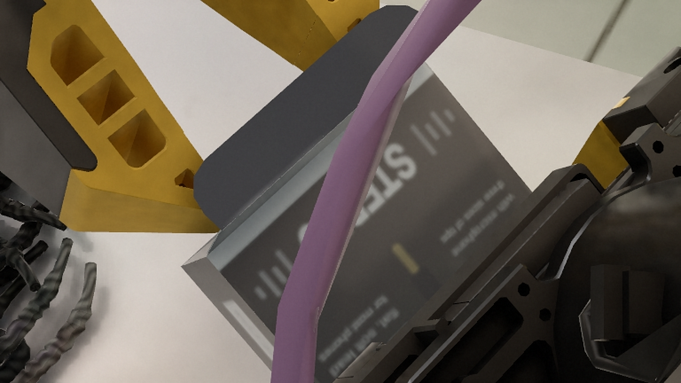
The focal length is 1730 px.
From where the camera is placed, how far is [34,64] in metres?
0.36

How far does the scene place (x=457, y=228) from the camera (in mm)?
397

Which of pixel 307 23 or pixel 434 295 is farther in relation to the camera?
pixel 307 23

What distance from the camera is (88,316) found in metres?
0.55

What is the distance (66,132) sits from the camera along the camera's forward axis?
1.197 ft

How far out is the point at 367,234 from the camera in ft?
1.28

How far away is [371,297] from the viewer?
1.271 feet

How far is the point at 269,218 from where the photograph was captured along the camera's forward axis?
38.1 cm

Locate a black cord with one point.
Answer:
(35, 214)

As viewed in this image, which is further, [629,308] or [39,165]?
[39,165]

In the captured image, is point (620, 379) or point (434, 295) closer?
point (620, 379)

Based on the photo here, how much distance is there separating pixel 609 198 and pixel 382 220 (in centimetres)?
8.2

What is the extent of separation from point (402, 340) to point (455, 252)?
84mm

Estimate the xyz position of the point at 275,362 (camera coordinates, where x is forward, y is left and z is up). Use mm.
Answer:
(200, 8, -20)

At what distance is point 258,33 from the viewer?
1.383 ft

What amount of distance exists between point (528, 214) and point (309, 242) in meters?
0.13

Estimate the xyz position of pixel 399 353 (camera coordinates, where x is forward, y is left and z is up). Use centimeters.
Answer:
(31.4, -1.1, -2.9)
